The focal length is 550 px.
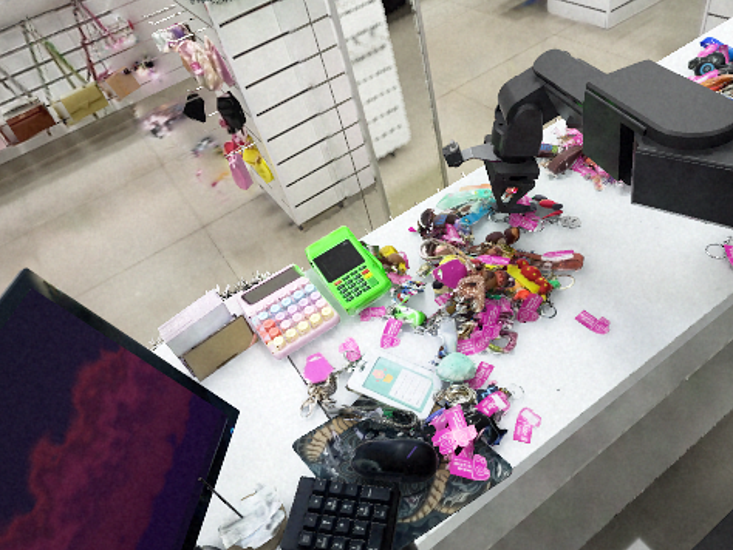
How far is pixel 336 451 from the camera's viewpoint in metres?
0.70

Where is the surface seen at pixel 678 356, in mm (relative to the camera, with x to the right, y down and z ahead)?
(643, 167, 1101)

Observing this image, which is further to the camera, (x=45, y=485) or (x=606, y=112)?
(x=606, y=112)

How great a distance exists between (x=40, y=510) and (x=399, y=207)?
169.7 centimetres

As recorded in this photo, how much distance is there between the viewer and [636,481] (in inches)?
58.61

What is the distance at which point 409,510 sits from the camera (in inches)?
24.69

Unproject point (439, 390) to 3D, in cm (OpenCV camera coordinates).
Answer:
(9.8, 15.1, 71.7)

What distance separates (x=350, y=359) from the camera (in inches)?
31.11

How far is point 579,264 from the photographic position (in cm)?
79.8

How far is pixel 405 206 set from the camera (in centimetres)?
206.0

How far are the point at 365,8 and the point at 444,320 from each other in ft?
3.75

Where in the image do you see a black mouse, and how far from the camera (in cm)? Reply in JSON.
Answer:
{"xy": [401, 464], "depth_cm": 62.8}

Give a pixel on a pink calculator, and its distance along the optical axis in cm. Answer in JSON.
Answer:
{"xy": [289, 328], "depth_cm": 81.7}

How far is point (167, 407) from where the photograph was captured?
0.58 meters

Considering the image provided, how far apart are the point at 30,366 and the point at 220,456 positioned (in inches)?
8.77

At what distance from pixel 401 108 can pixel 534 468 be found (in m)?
1.23

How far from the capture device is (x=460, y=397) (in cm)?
68.7

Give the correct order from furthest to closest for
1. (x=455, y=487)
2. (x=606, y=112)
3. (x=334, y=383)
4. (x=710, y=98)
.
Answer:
(x=334, y=383), (x=455, y=487), (x=606, y=112), (x=710, y=98)

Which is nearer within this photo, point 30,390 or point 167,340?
point 30,390
